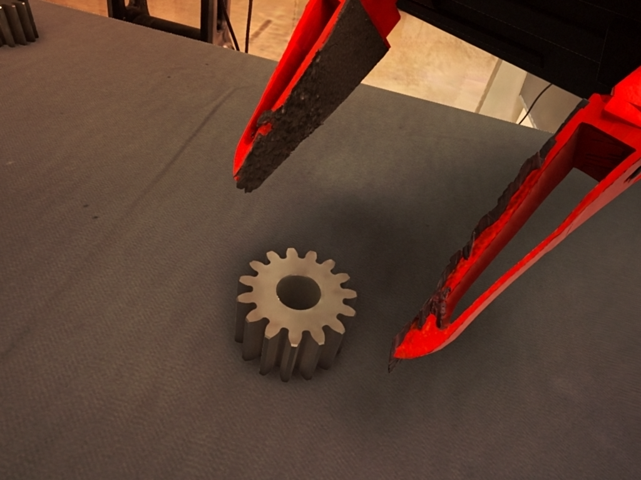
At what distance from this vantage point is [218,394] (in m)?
0.13

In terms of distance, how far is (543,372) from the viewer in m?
0.16

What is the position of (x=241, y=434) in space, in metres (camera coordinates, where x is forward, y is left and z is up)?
(0.124, 0.025, -0.062)

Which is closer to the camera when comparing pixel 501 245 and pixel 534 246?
pixel 501 245

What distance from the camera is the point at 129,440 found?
11.7cm

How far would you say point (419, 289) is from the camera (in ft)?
0.60

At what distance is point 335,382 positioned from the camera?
0.14 metres

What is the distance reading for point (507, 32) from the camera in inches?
4.16

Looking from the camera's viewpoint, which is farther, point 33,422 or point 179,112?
point 179,112

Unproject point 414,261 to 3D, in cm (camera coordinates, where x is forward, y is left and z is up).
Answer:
(19.4, -4.6, -1.1)

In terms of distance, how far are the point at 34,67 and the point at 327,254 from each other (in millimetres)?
240

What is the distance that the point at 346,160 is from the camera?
24.9 centimetres

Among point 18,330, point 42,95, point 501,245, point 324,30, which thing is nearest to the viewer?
point 501,245

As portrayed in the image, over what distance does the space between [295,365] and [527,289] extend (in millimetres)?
126

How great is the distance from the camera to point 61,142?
210 mm

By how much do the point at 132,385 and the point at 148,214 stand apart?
0.09 m

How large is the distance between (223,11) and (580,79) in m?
0.66
